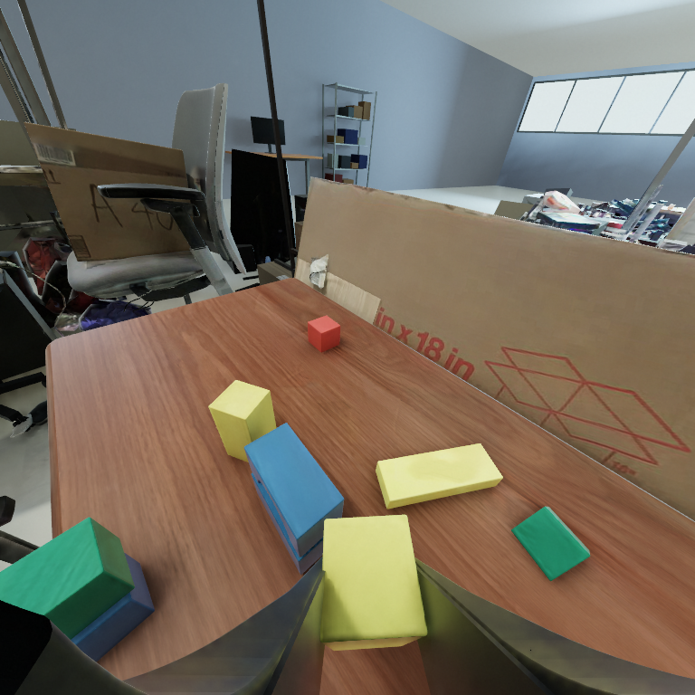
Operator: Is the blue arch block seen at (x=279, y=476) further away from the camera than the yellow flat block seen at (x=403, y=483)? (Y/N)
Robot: N
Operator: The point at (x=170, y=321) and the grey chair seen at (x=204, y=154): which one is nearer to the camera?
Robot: the point at (x=170, y=321)
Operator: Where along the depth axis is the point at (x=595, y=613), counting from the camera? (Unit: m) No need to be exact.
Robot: 0.15m
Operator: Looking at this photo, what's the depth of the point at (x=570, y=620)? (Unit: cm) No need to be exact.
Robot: 15cm
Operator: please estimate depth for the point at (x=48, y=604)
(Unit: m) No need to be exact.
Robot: 0.10m
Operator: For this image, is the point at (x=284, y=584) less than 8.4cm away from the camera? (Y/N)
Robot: N
